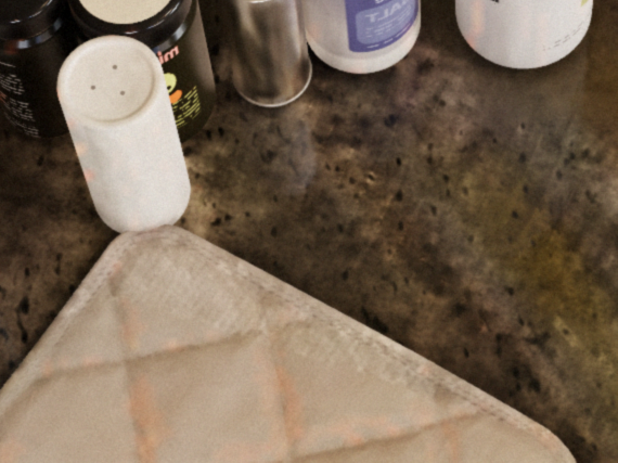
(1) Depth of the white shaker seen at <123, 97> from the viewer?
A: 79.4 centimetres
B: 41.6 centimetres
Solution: A
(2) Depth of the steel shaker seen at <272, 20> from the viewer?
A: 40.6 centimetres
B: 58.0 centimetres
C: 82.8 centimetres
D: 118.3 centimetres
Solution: C
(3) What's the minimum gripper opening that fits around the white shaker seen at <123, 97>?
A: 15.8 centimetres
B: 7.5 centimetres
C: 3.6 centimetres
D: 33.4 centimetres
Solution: C
